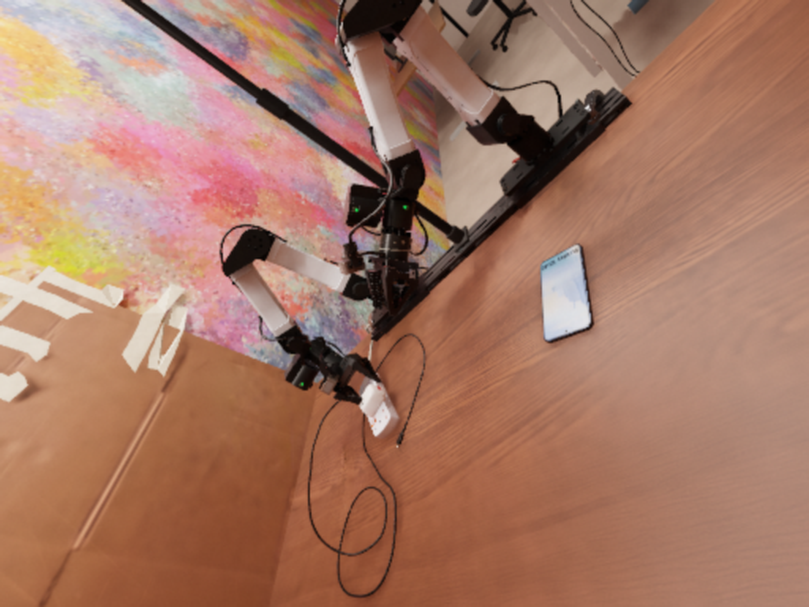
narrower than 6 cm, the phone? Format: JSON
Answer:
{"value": false}
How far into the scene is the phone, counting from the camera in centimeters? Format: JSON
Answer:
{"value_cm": 55.1}
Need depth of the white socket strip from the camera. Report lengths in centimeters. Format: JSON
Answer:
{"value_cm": 81.6}
